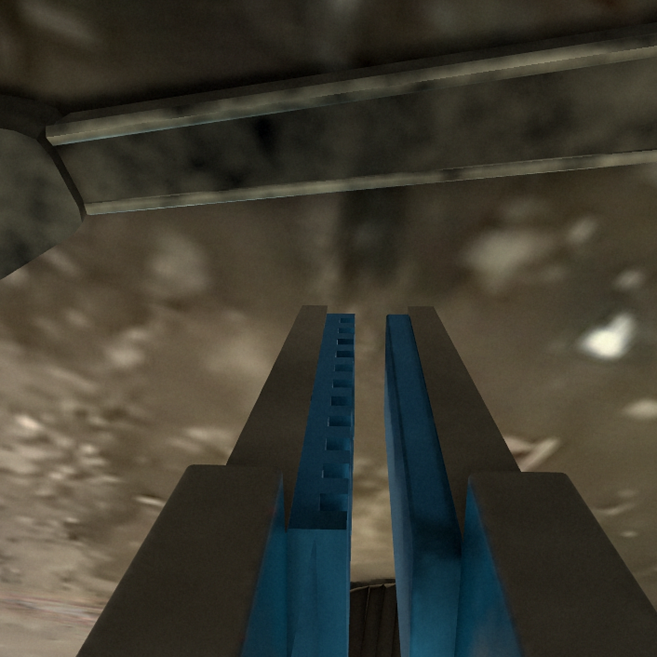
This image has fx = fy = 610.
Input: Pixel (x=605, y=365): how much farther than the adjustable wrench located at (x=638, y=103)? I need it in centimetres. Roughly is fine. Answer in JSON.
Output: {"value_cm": 4}
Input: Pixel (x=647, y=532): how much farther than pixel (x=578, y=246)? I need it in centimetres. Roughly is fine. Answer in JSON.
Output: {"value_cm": 7}
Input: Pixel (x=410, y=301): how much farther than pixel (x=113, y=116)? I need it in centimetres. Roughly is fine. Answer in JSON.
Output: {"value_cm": 3}
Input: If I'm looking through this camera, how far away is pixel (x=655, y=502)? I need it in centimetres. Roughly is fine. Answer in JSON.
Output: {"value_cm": 15}
